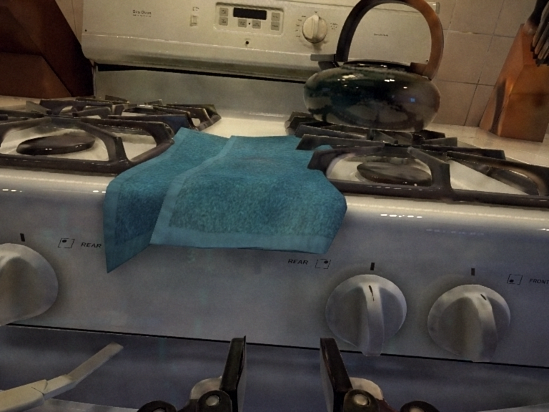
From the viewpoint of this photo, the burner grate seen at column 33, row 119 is 32 cm away.
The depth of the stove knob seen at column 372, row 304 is 20 cm.
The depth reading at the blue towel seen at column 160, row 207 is 21 cm.
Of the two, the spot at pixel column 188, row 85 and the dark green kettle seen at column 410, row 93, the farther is the spot at pixel column 188, row 85.
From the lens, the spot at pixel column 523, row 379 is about 26 cm away.
